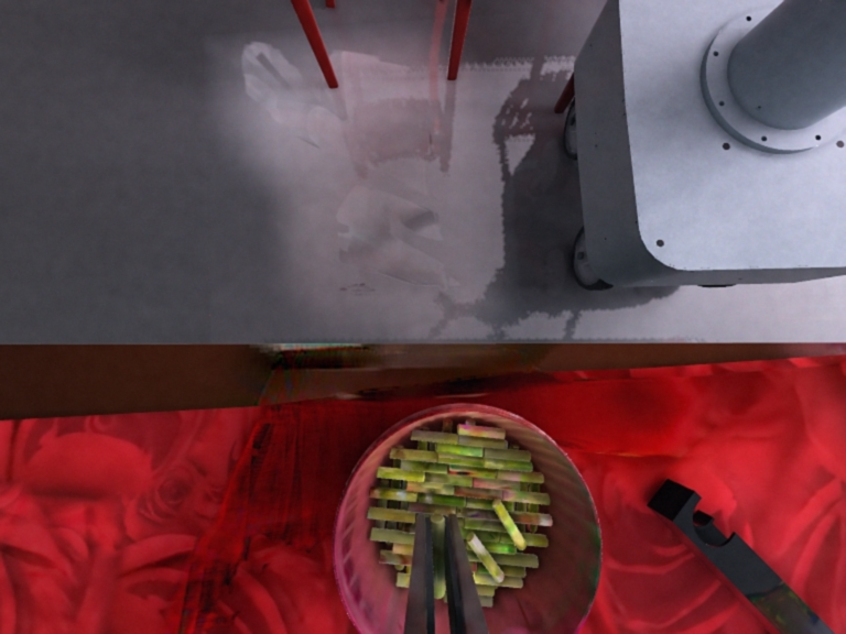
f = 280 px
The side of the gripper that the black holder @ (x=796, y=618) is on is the right.
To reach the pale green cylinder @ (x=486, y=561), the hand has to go right.
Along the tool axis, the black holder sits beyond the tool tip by 6.3 cm.
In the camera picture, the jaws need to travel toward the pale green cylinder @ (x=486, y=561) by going down.
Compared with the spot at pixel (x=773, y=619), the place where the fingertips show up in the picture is higher.
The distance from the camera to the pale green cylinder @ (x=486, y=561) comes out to 20.3 cm.
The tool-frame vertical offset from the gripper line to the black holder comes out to 9.4 cm down.
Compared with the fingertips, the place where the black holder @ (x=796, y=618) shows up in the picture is lower.
